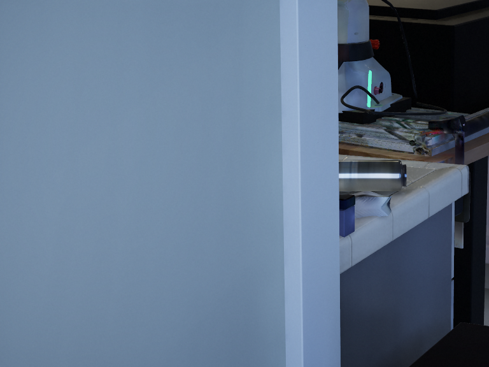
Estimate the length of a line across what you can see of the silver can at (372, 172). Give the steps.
Real size ≈ 5.0 cm
Endpoints: (372, 160), (372, 190)
Apparent size = 190 − 160 = 30 px
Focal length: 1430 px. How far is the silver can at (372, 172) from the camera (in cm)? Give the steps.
Distance = focal length × real size ÷ apparent size = 1430 × 5.0 ÷ 30 = 238.3 cm
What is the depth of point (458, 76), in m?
3.087
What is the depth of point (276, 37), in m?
1.767
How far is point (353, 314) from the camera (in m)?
2.140
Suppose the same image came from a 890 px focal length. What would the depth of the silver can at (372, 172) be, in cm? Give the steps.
Distance = focal length × real size ÷ apparent size = 890 × 5.0 ÷ 30 = 148.3 cm
